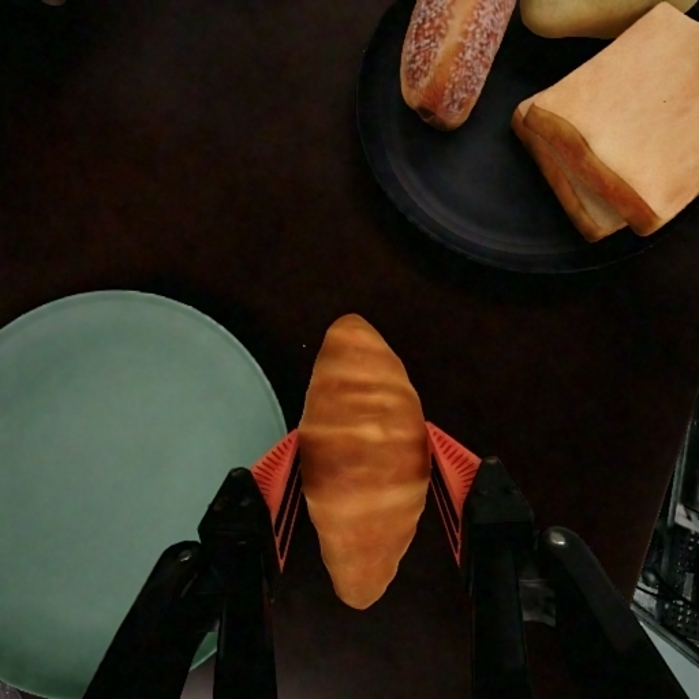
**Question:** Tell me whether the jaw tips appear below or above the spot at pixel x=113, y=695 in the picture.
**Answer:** Above

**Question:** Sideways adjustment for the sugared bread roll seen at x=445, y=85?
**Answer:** Right by 52mm

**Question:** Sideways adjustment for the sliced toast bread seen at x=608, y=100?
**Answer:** Right by 151mm

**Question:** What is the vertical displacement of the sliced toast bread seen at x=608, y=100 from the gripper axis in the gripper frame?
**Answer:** Up by 185mm

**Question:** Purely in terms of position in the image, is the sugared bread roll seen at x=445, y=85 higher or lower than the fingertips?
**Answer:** Higher

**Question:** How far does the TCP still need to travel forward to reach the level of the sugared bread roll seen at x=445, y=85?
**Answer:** 110mm

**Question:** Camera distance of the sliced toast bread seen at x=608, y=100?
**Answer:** 230mm

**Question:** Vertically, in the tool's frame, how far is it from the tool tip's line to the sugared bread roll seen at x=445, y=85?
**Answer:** Up by 198mm

